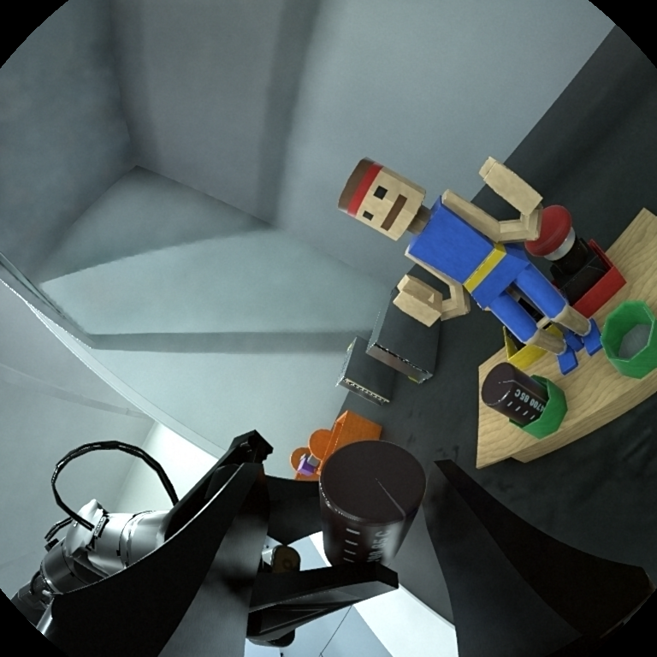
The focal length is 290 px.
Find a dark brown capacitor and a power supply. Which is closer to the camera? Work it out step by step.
Dark brown capacitor: pixel (386, 483), depth ≈ 6.5 cm
Power supply: pixel (378, 387), depth ≈ 51.3 cm
Depths: 6.5 < 51.3
Answer: dark brown capacitor
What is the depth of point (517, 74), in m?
0.30
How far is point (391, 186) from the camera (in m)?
0.12
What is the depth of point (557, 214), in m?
0.13
